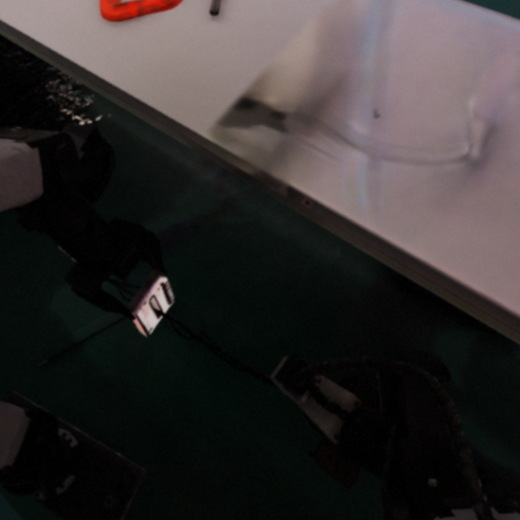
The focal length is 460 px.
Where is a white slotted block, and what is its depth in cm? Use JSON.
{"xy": [158, 281], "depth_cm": 60.7}
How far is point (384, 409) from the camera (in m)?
0.416
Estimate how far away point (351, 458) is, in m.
0.466
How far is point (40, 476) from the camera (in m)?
0.459
